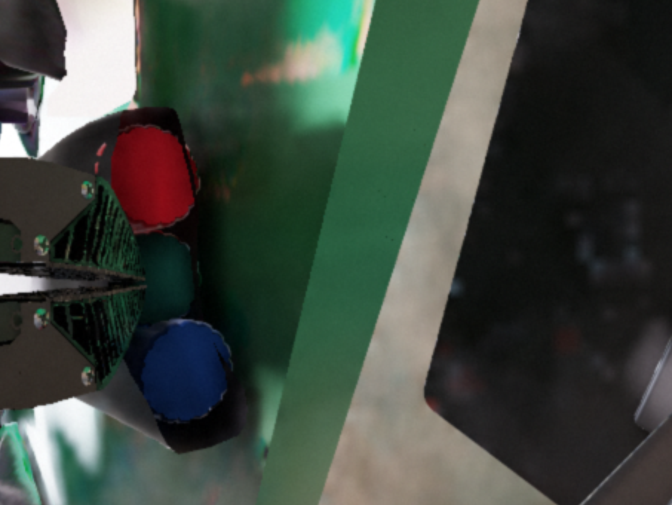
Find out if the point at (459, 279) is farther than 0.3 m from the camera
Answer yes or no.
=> yes
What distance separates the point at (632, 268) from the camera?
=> It's roughly 0.524 m from the lens.
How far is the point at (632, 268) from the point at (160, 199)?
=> Estimated: 0.484 m.
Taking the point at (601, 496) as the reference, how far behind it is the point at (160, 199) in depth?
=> The point at (160, 199) is 0.043 m farther back.
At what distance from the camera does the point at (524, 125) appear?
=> I'd say 0.588 m.
